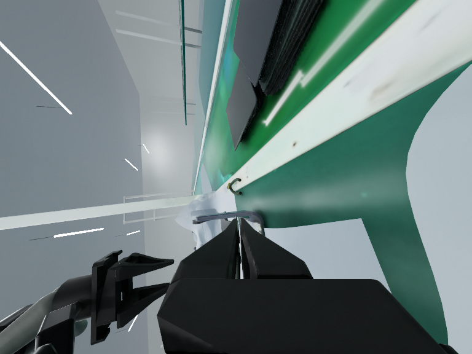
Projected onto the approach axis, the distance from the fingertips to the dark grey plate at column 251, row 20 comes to 15.7 cm.
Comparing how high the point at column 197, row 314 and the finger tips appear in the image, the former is lower.
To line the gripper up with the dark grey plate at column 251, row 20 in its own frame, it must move 22.4 cm up.
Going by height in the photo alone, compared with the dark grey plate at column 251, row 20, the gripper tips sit lower.
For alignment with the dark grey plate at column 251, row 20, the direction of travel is right.
